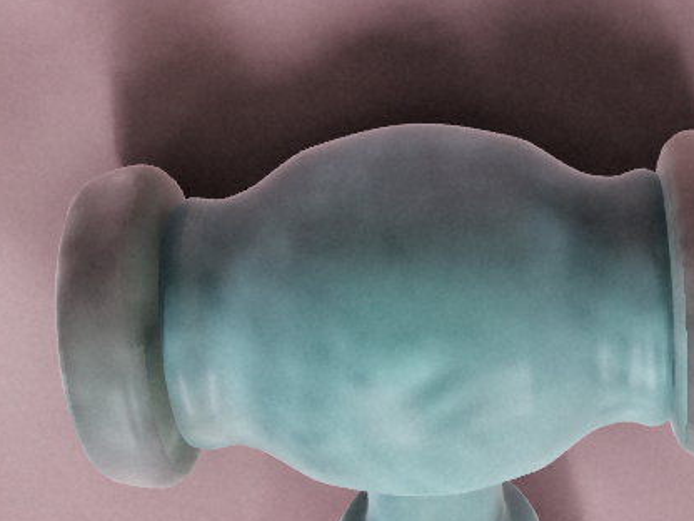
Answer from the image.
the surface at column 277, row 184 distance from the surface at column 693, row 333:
0.04 m
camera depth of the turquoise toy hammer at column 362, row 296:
0.15 m
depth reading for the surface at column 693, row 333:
0.15 m
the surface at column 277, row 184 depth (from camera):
0.16 m
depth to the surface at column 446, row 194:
0.16 m
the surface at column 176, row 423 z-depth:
0.17 m
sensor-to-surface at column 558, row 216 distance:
0.16 m
